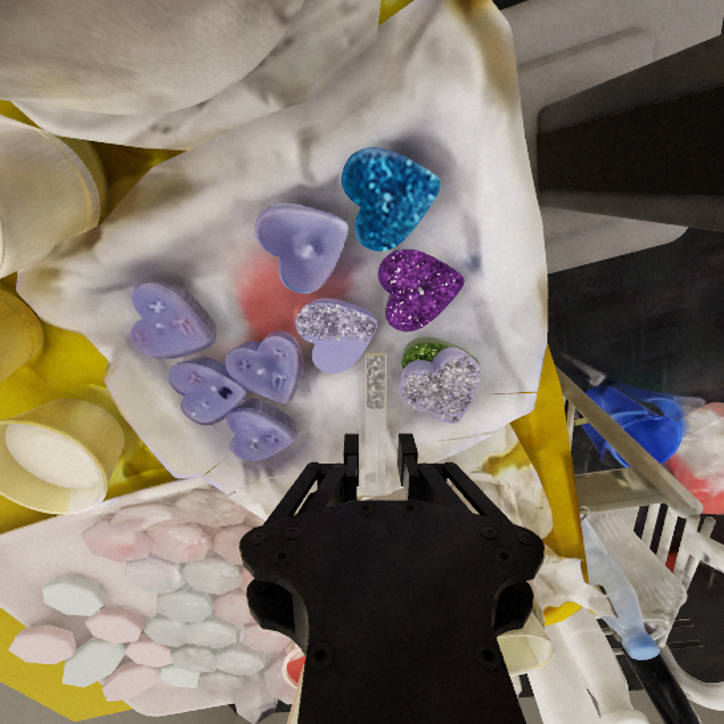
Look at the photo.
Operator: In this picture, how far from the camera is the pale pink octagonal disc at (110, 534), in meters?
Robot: 0.242 m
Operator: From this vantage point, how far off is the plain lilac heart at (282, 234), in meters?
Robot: 0.144 m
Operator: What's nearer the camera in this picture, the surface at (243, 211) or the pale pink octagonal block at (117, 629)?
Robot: the surface at (243, 211)
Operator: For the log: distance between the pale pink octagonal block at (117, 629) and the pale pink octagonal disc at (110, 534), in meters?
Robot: 0.136 m
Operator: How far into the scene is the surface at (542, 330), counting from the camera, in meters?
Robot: 0.156 m
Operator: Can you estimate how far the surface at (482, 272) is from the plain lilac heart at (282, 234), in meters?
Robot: 0.089 m
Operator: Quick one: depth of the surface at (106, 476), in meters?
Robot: 0.187 m
